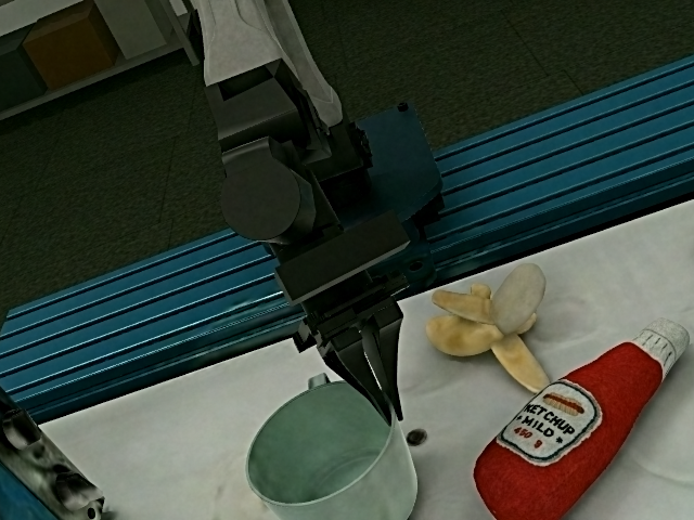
(1) Is the separation between the spot at pixel <415, 221> and the camera under 200 cm? True or false?
Solution: true
(2) Report the depth value at the red plush ketchup bottle at <547, 427>.
Solution: 65.3 cm
(3) Along the viewing direction, how far away is the peeled toy banana at <468, 325>?
Solution: 82.0 cm
(4) What's the range from the camera to the spot at pixel <664, 334>?
Solution: 72.0 cm
